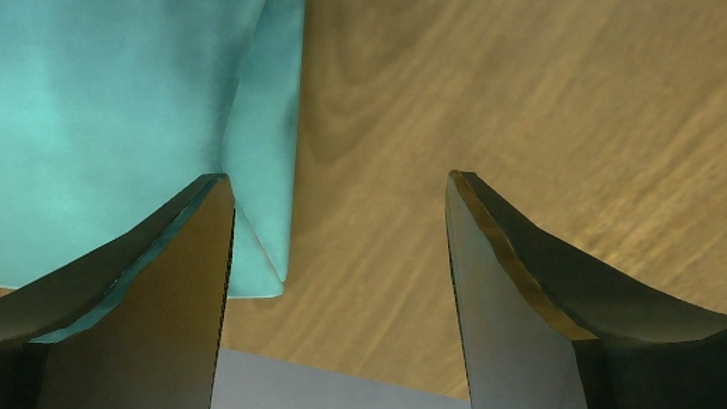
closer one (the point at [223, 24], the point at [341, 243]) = the point at [223, 24]
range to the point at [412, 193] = 0.209 meters
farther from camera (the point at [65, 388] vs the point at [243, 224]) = the point at [243, 224]
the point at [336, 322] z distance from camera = 0.267 meters
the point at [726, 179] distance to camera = 0.198 meters
